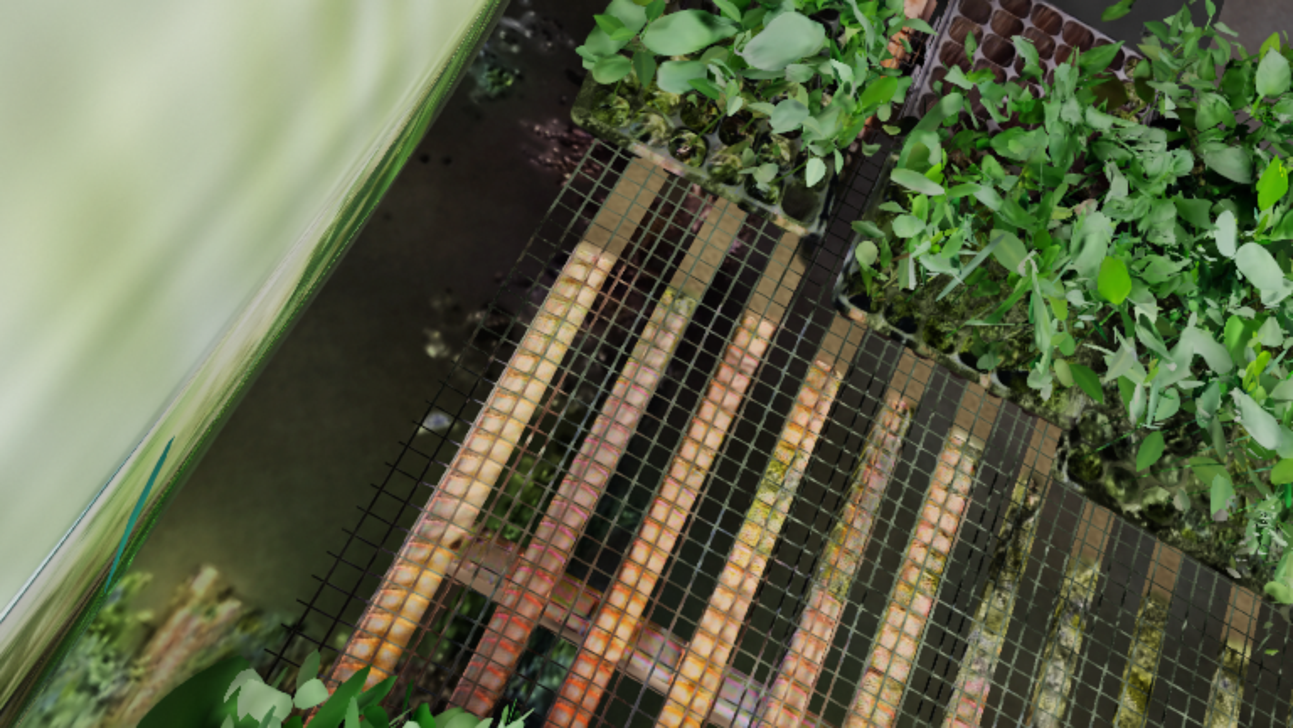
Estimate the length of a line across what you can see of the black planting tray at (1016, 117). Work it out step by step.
Physical size ≈ 32.2 cm
Edges: (887, 156), (1203, 254)
Size in pixels = √((1203 − 887)² + (254 − 156)²) = 331 px
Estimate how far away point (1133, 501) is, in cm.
111.7
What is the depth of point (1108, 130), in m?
1.077
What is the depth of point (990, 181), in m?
1.021
